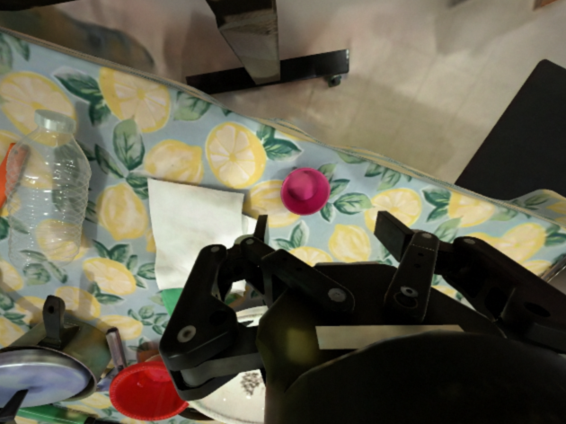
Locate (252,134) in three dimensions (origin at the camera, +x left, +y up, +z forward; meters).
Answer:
(0.038, 0.094, 0.235)

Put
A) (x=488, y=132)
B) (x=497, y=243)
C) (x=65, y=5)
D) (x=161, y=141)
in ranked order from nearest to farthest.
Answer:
(x=161, y=141)
(x=497, y=243)
(x=65, y=5)
(x=488, y=132)

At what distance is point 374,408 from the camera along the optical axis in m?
0.029

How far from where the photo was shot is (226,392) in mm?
395

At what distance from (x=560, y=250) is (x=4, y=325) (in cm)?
97.8

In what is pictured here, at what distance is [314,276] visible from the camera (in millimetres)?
78

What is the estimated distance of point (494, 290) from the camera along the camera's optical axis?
0.089 metres

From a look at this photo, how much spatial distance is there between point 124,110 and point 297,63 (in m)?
0.740

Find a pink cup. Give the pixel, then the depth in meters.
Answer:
(307, 184), 0.259 meters

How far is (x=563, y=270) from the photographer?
31.9 cm

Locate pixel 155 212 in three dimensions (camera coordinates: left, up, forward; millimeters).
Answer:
(176, -1, 266)

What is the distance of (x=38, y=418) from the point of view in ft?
1.471

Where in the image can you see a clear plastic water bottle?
(48, 234)

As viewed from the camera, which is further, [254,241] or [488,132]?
[488,132]

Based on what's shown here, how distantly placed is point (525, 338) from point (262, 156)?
0.238 m

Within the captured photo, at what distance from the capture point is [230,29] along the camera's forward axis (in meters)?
0.317

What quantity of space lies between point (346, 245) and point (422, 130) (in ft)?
3.150

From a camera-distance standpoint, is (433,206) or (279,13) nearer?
(433,206)

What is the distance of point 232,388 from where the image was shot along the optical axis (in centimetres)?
40.1

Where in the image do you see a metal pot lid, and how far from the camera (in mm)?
[37, 384], 303 mm
